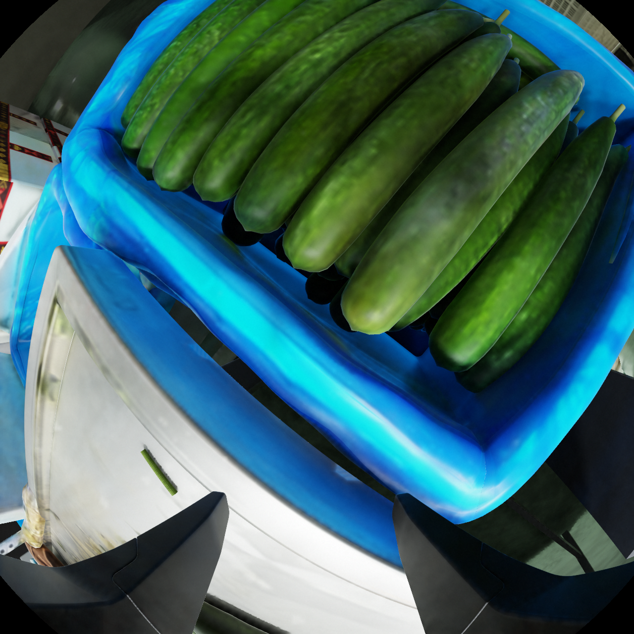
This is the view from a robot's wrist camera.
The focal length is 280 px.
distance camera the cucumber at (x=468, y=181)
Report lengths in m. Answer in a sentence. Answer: Relative to the camera, the cucumber at (x=468, y=181) sits at a depth of 0.11 metres.
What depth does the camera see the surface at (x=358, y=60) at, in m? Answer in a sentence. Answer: Relative to the camera, the surface at (x=358, y=60) sits at a depth of 0.11 metres.
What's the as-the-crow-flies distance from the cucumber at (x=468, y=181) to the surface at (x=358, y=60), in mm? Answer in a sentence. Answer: A straight line from the cucumber at (x=468, y=181) to the surface at (x=358, y=60) would be 92 millimetres long.
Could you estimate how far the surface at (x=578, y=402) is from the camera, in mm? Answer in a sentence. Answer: Looking through the camera, the surface at (x=578, y=402) is about 94 millimetres away.
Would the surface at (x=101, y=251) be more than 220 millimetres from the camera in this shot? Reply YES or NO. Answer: NO
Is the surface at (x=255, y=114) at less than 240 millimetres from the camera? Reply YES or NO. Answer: YES
